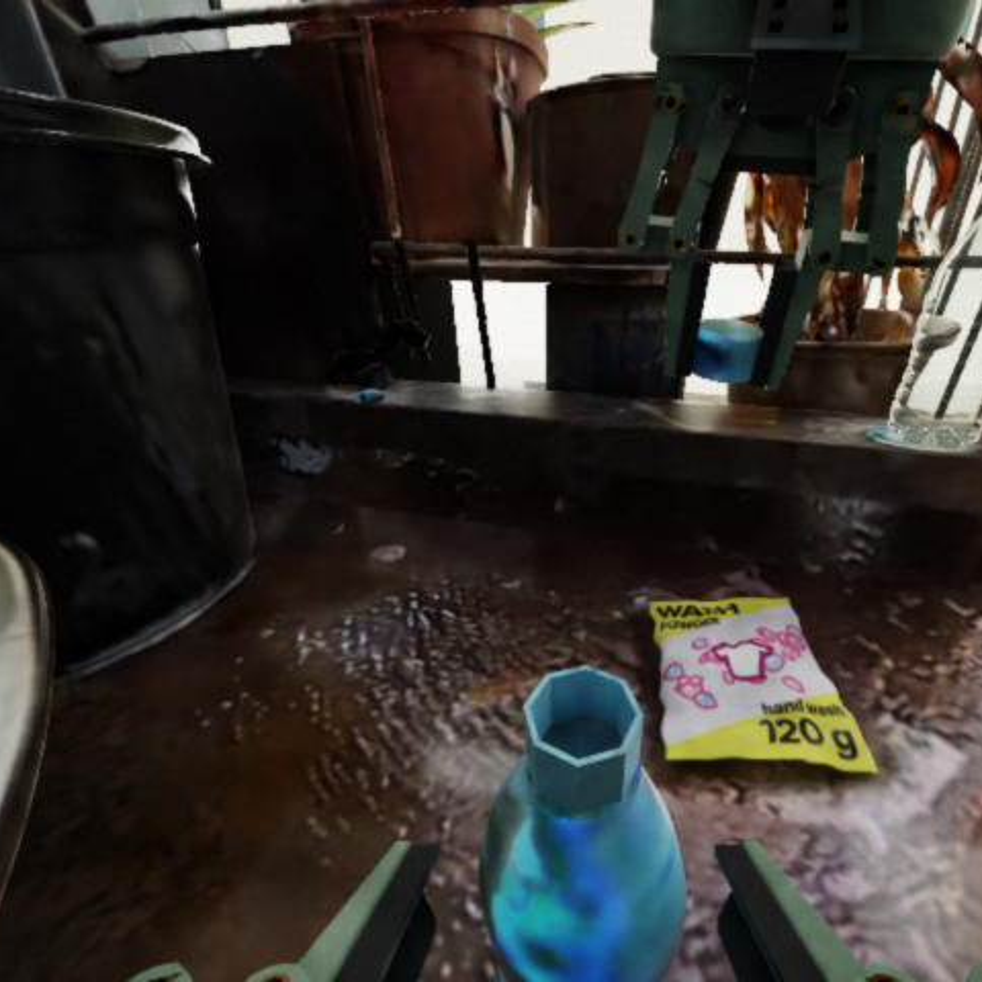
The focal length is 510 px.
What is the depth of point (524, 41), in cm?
42.3
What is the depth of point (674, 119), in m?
0.180
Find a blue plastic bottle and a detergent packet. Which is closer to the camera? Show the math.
Blue plastic bottle: at (541, 862), depth ≈ 11.4 cm
Detergent packet: at (743, 678), depth ≈ 30.4 cm
Depths: 11.4 < 30.4
Closer: blue plastic bottle
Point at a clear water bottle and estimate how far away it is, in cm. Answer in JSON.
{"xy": [958, 342], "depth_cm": 34.1}
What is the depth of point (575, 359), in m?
0.506
